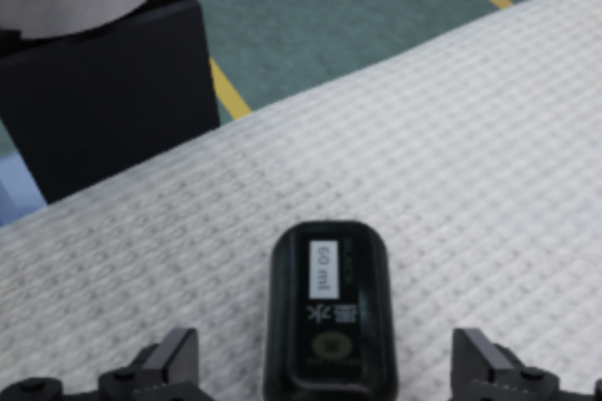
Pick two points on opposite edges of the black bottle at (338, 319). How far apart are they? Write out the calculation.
Actual size ≈ 4.7 cm
Endpoints: (265, 319), (392, 319)
Size in the image = 392 − 265 = 127 px
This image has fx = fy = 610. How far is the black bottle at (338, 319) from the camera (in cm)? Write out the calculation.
Distance from the camera = focal length × actual size ÷ size in the image = 610 × 4.7 ÷ 127 = 22.6 cm
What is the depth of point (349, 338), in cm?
21.8
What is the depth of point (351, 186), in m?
0.29
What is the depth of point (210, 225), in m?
0.28
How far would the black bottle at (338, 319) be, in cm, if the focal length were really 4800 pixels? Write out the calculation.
Distance from the camera = focal length × actual size ÷ size in the image = 4800 × 4.7 ÷ 127 = 177.6 cm
